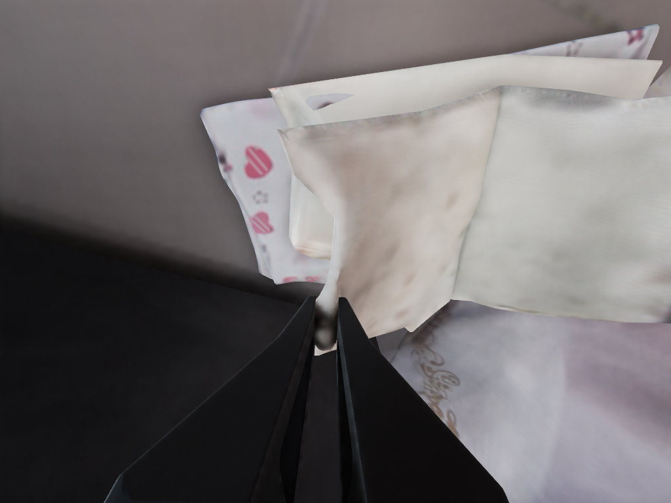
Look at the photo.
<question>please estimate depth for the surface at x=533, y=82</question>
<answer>~6.6 in</answer>
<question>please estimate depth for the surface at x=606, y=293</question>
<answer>~7.0 in</answer>
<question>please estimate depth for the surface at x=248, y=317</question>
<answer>~9.5 in</answer>
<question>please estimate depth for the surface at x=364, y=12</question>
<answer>~6.5 in</answer>
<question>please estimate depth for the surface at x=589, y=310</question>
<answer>~7.6 in</answer>
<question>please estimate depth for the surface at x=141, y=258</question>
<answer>~10.2 in</answer>
